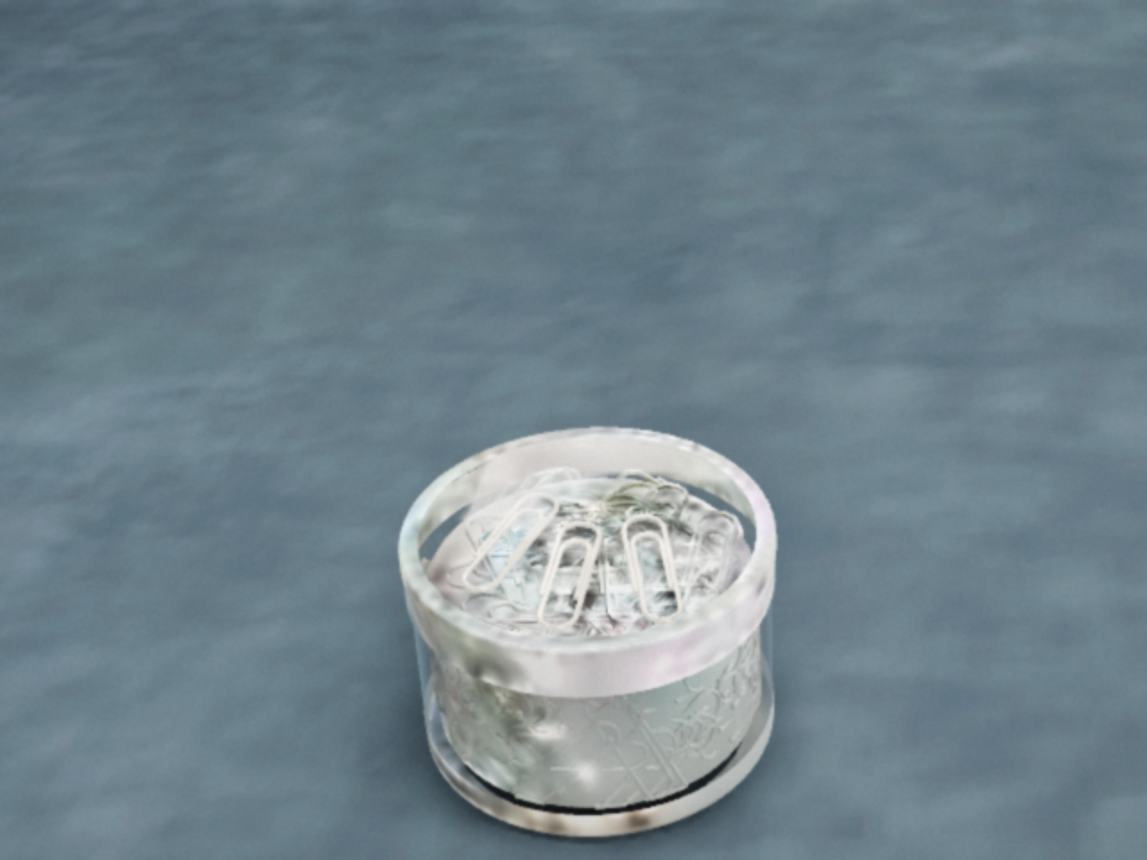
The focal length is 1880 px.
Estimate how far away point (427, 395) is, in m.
0.403
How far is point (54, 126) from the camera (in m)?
0.545
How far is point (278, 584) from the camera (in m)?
0.349
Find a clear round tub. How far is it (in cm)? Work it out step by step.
Pixel: (687, 728)
Edge pixels: (428, 738), (773, 714)
Apparent span = √((773 - 428)² + (738 - 714)²) = 346 px
True span ≈ 5.5 cm
Distance = focal length · true span / apparent span = 1880 · 5.5 / 346 = 29.9 cm
